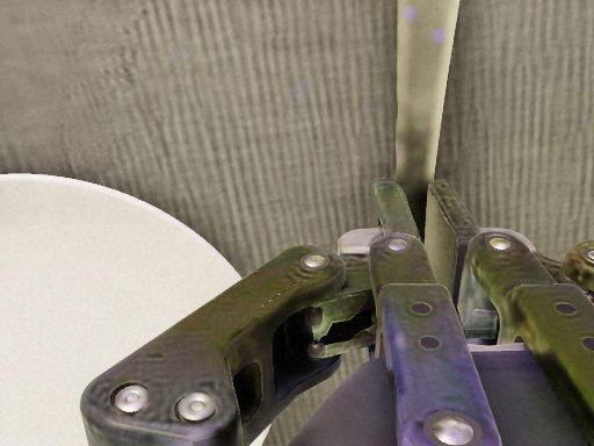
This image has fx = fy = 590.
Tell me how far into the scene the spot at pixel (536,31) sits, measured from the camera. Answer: Around 16.2 cm
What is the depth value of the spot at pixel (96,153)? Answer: Around 17.5 cm
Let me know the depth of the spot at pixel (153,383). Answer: Around 8.8 cm
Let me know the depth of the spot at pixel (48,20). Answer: Around 15.9 cm
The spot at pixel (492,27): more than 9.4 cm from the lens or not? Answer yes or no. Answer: Yes
